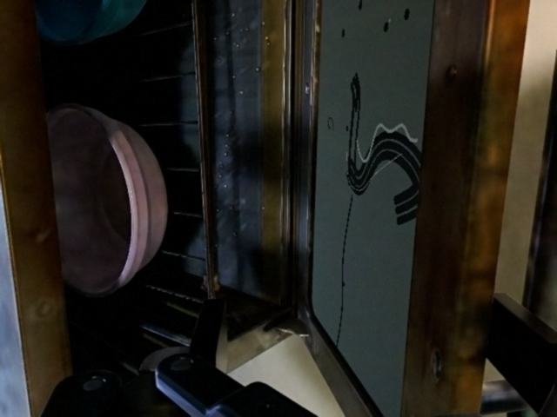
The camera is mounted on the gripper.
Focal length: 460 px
At what distance from the camera does point <110, 366> appear? (in millimeters)

~267 millimeters

At what distance from the camera does point <452, 64> appear? (in millimeters)

~143 millimeters

At what distance from the camera does point <130, 327> appear? (in millimeters)

~309 millimeters

At what distance from the camera does point <473, 214> appear? (in millimeters)

~139 millimeters

At what distance from the camera does point <436, 396> appear? (in millimeters)

~159 millimeters

At what distance from the camera does point <90, 284> appear? (in millimeters)

~297 millimeters

Camera-to-point <244, 120> range? (in millimeters)

~340 millimeters

